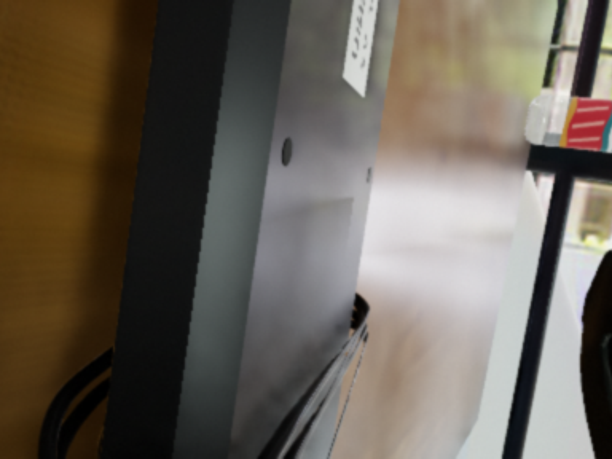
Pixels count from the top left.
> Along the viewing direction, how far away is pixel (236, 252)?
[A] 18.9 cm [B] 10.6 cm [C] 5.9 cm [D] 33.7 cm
B
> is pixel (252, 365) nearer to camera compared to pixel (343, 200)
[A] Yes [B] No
A
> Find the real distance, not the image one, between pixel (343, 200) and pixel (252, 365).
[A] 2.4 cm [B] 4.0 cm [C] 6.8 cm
C
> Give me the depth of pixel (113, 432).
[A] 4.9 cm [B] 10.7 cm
B
